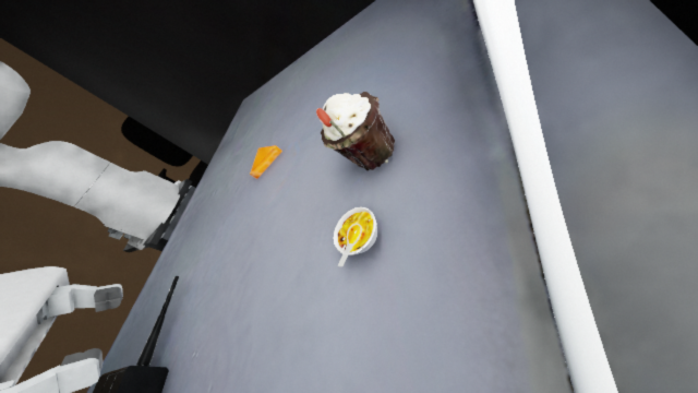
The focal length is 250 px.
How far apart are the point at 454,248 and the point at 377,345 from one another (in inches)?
3.06

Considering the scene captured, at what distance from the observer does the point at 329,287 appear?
0.669 ft

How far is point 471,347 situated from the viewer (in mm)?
129

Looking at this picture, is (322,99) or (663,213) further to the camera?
(322,99)

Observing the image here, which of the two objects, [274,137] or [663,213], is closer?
[663,213]

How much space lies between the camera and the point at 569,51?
18.0 cm

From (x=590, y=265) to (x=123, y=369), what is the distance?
0.397 meters

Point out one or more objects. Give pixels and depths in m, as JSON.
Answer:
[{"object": "small white bowl", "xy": [346, 234], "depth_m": 0.201}, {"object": "black handheld electronics", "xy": [131, 380], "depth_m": 0.253}, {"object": "orange triangle block", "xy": [271, 154], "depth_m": 0.389}, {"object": "brown chocolate dessert", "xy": [341, 131], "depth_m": 0.197}]

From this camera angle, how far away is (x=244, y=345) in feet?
0.752

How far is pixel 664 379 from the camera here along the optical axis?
91mm

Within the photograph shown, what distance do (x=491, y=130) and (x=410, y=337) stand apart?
0.154 meters

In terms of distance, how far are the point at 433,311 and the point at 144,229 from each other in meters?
0.652

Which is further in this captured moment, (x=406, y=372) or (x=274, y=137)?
(x=274, y=137)

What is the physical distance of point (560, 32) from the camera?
0.636 ft

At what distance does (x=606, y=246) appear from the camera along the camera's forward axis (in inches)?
4.65

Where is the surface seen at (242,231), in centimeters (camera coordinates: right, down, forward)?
(-14.4, 4.8, 34.0)

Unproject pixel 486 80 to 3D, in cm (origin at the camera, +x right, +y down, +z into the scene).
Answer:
(11.7, -9.9, 21.4)

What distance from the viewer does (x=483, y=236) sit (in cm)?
15.3
